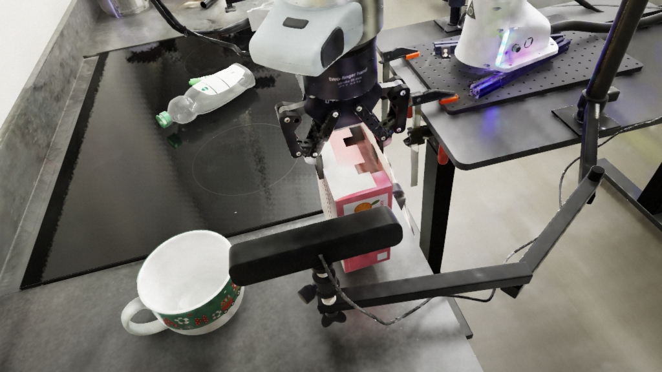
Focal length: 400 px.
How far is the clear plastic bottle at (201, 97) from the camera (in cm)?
88.7
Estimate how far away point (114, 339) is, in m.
0.543
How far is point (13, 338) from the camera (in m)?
0.559
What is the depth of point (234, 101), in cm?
91.4
